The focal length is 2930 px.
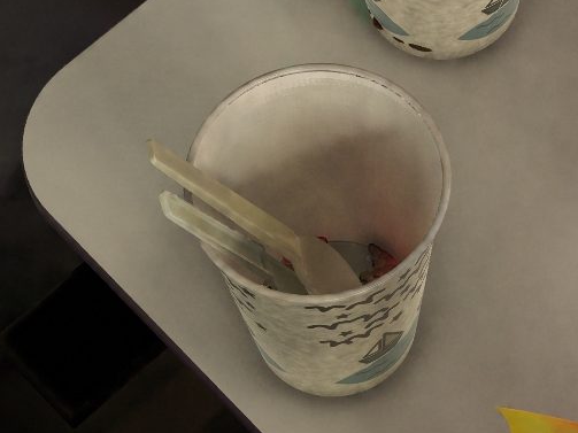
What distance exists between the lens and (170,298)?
1.08 metres

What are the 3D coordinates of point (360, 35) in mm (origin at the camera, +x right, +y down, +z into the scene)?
(27, -69, 1120)

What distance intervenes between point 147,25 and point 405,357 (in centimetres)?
17.3

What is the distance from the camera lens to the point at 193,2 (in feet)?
3.71

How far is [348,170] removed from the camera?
1.03m

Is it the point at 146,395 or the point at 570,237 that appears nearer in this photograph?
the point at 570,237

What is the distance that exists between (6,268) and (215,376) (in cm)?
86.8

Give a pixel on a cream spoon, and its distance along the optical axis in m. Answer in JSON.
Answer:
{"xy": [301, 252], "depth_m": 1.031}

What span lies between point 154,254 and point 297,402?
81mm

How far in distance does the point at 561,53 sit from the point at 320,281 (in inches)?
5.52

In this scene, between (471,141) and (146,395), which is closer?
(471,141)

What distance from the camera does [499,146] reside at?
1.09 metres

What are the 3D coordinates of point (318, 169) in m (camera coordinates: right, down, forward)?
(0.011, -0.017, 1.036)

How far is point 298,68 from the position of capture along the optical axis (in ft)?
3.23

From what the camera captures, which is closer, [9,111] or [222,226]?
[222,226]

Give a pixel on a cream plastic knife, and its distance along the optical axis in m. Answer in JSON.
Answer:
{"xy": [266, 265], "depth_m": 1.000}

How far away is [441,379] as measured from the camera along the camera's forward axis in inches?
41.56

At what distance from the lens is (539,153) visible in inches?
42.99

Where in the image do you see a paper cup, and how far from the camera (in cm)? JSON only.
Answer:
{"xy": [331, 163], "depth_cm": 103.3}

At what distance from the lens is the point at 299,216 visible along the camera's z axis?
105.8 centimetres
